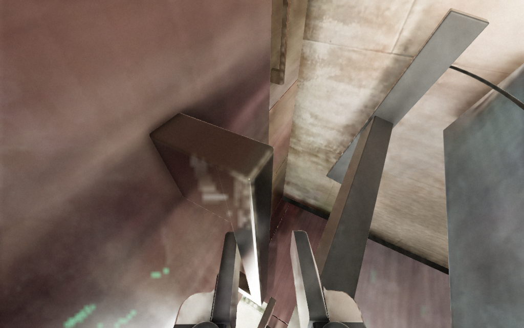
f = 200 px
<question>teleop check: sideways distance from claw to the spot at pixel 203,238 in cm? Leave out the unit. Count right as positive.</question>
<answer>-3.6</answer>
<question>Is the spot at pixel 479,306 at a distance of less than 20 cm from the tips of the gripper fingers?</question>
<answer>No</answer>
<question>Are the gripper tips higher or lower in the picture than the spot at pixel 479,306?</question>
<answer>Higher</answer>
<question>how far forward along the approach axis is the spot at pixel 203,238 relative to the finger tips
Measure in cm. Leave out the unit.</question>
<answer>0.8</answer>
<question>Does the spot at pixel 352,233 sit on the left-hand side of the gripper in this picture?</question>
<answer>No</answer>
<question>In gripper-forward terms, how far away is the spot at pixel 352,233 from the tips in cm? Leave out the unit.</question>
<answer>18.9</answer>
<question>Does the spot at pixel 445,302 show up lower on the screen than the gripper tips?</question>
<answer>Yes</answer>
